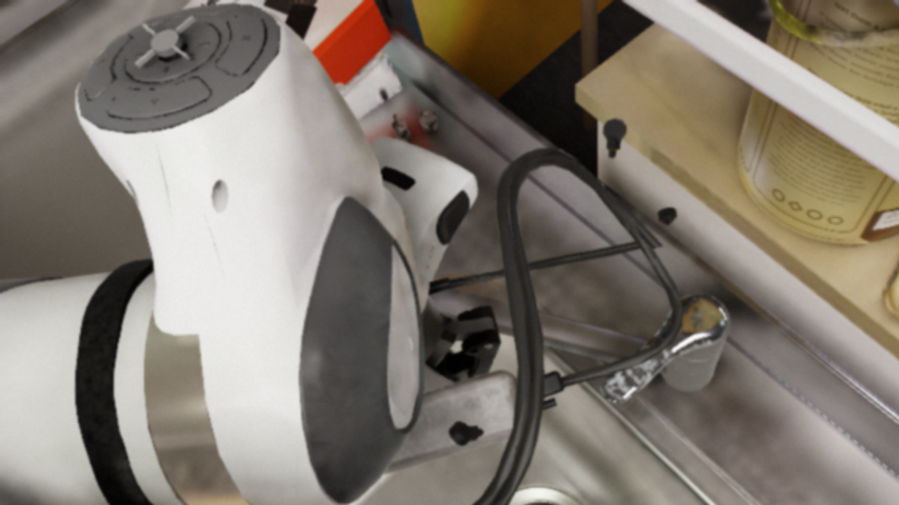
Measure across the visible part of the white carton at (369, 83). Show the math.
True span ≈ 4.2 cm
Edges: (360, 70), (382, 102)
Apparent span = √((382 - 360)² + (102 - 70)²) = 39 px
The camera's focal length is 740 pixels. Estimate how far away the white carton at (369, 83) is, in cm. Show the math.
Depth = focal length · true span / apparent span = 740 · 4.2 / 39 = 79.7 cm
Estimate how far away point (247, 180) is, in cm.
23.0
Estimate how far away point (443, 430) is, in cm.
35.6
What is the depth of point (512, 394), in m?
0.357
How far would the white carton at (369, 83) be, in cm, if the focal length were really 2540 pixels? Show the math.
Depth = focal length · true span / apparent span = 2540 · 4.2 / 39 = 273.5 cm
